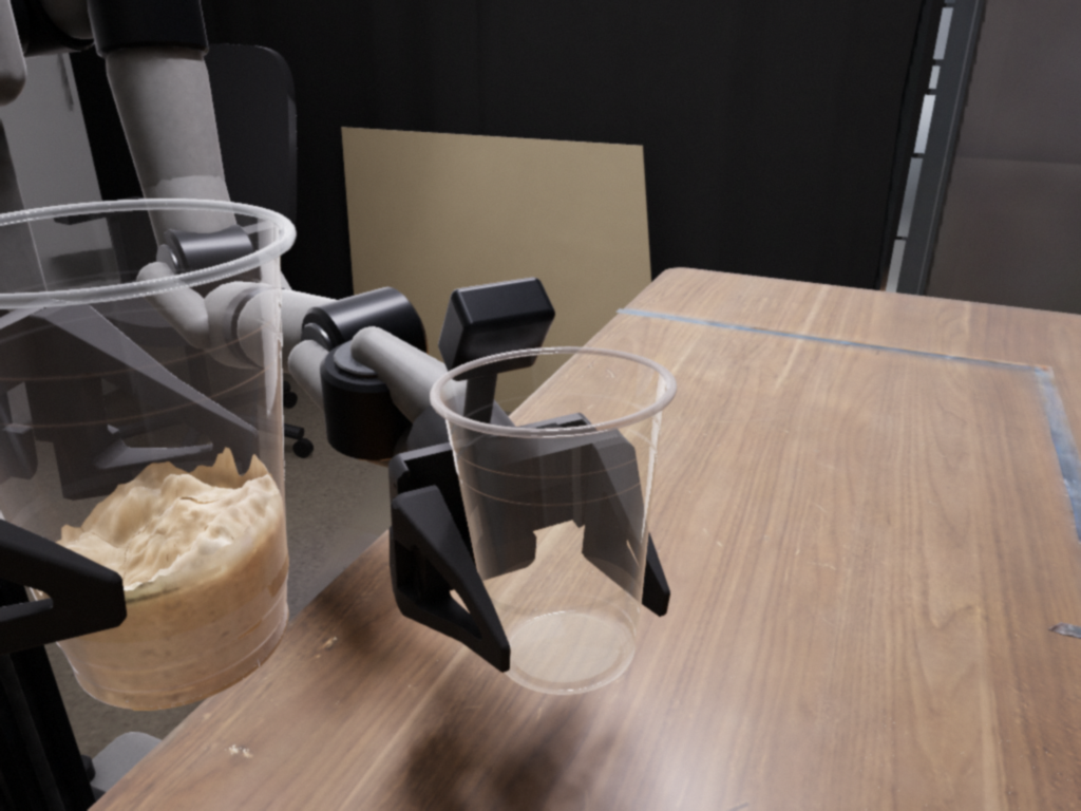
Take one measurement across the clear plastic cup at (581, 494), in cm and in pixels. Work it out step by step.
Physical size ≈ 13.9 cm
Endpoints: (541, 347), (628, 666)
Apparent size = sqrt((628 - 541)^2 + (666 - 347)^2) = 331 px
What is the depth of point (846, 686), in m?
0.47
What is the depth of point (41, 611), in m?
0.20
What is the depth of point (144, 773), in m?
0.41
